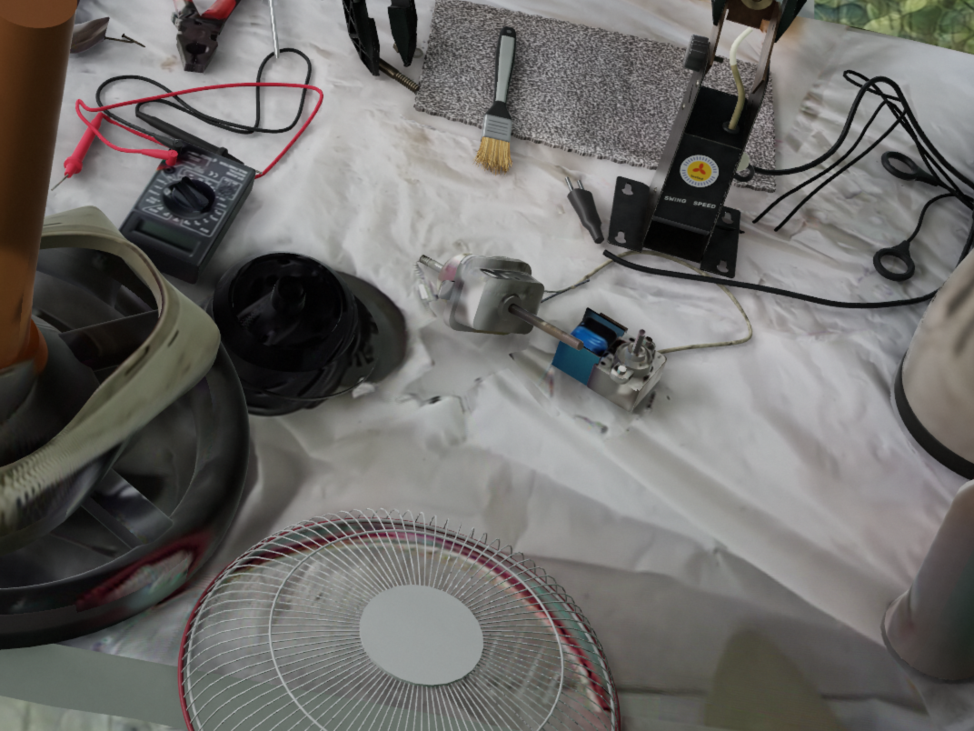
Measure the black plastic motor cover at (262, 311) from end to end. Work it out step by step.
Real span ≈ 11.6 cm
Edge pixels: (211, 311), (357, 311)
Span in pixels = 357 - 211 = 146 px
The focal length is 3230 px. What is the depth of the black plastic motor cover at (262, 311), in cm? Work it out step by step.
Distance = focal length * real span / span in pixels = 3230 * 11.6 / 146 = 256.6 cm
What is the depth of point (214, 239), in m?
2.592
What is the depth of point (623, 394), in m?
2.591
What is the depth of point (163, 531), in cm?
235.4
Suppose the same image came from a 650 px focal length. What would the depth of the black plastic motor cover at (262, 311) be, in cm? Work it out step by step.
Distance = focal length * real span / span in pixels = 650 * 11.6 / 146 = 51.6 cm
